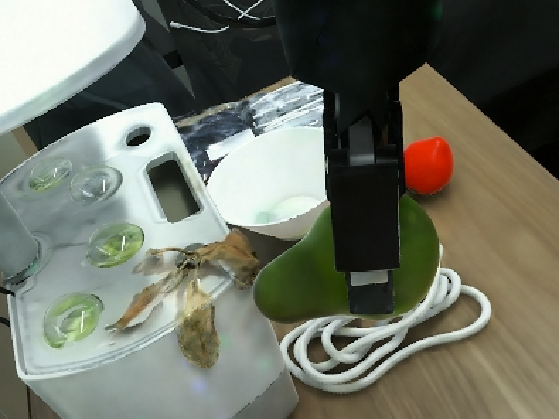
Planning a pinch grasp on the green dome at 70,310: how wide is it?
41 mm

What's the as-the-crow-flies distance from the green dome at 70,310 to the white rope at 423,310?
240 mm

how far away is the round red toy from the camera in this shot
603 mm

